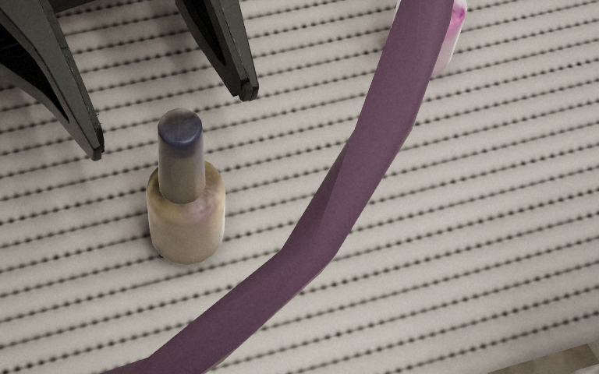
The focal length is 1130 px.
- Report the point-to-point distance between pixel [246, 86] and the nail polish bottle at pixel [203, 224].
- In the real scene, pixel [246, 86] and the nail polish bottle at pixel [203, 224] are separated by 4.8 centimeters, point to point.
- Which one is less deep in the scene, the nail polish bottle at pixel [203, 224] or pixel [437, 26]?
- Looking at the nail polish bottle at pixel [203, 224] and pixel [437, 26], the camera sits closer to pixel [437, 26].
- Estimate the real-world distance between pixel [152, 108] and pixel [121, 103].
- In the real scene, pixel [152, 108] and pixel [121, 103] are separated by 1.2 centimeters, point to point.
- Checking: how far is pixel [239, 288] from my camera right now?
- Relative to the camera, pixel [239, 288] sits at a depth of 16.2 centimeters.
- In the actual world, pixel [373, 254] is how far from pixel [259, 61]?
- Going straight from pixel [373, 254] to pixel [259, 61] covers 9.4 centimeters.
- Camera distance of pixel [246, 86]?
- The camera is separated from pixel [246, 86] by 37.5 centimeters.
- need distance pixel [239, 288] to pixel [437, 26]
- A straight line from pixel [239, 288] to pixel [437, 26] would be 4.9 centimeters long.
